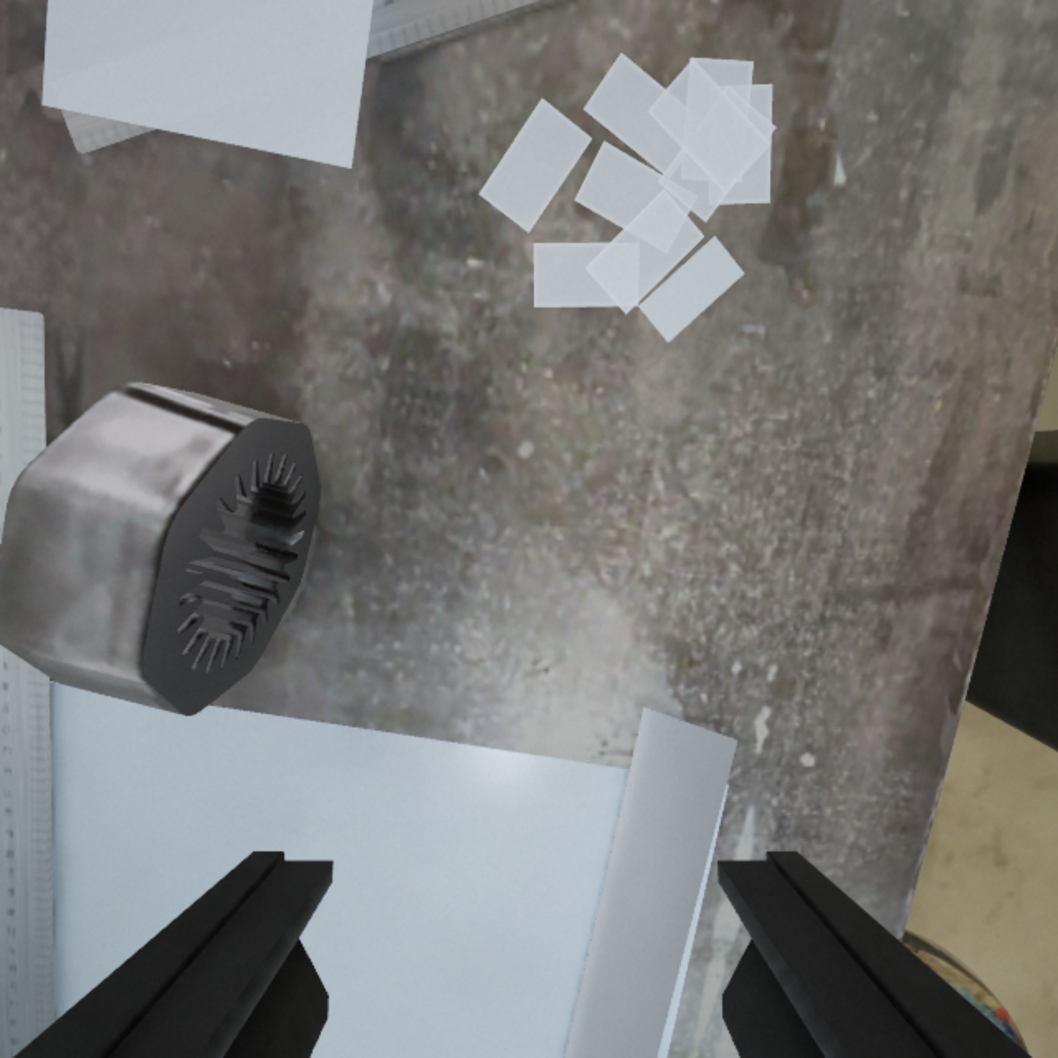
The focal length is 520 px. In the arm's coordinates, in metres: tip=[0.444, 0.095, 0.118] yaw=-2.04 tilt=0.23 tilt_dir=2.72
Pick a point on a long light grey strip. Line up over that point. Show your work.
Long light grey strip: pixel (667, 848)
Going straight down, the gripper lands at: (523, 614)
Error right in the picture ≈ 0.065 m
Error up in the picture ≈ -0.111 m
Picture right, in the arm's axes = (cos(yaw), sin(yaw)) = (cos(-2.04), sin(-2.04)) = (-0.452, -0.892)
Picture up, in the arm's axes = (-sin(yaw), cos(yaw)) = (0.892, -0.452)
Move = error right × picture right + error up × picture up = 0.065 × (-0.452, -0.892) + (-0.111) × (0.892, -0.452) = (-0.128, -0.008) m
Goal = tip + move = (0.444, 0.095) + (-0.128, -0.008) = (0.316, 0.087) m
Length of the move = √((-0.128)² + (-0.008)²) = 0.128 m
Lined up already (within 0.02 m)? 0.128 ≥ 0.02, so no
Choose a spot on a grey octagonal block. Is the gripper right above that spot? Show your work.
Grey octagonal block: pixel (179, 458)
Going straight down, the gripper lands at: (523, 614)
Error right in the picture ≈ -0.090 m
Error up in the picture ≈ 0.069 m
Picture right, in the arm's axes = (cos(yaw), sin(yaw)) = (cos(-2.04), sin(-2.04)) = (-0.452, -0.892)
Picture up, in the arm's axes = (-sin(yaw), cos(yaw)) = (0.892, -0.452)
Move = error right × picture right + error up × picture up = -0.090 × (-0.452, -0.892) + 0.069 × (0.892, -0.452) = (0.102, 0.049) m
Goal = tip + move = (0.444, 0.095) + (0.102, 0.049) = (0.546, 0.144) m
Length of the move = √(0.102² + 0.049²) = 0.113 m
Lined up (within 0.02 m)? 0.113 ≥ 0.02, so no
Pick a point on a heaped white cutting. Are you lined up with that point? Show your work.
Heaped white cutting: pixel (713, 146)
Going straight down, the gripper lands at: (523, 614)
Error right in the picture ≈ 0.071 m
Error up in the picture ≈ 0.184 m
Picture right, in the arm's axes = (cos(yaw), sin(yaw)) = (cos(-2.04), sin(-2.04)) = (-0.452, -0.892)
Picture up, in the arm's axes = (-sin(yaw), cos(yaw)) = (0.892, -0.452)
Move = error right × picture right + error up × picture up = 0.071 × (-0.452, -0.892) + 0.184 × (0.892, -0.452) = (0.132, -0.147) m
Goal = tip + move = (0.444, 0.095) + (0.132, -0.147) = (0.576, -0.052) m
Length of the move = √(0.132² + (-0.147)²) = 0.198 m
Lined up (within 0.02 m)? 0.198 ≥ 0.02, so no
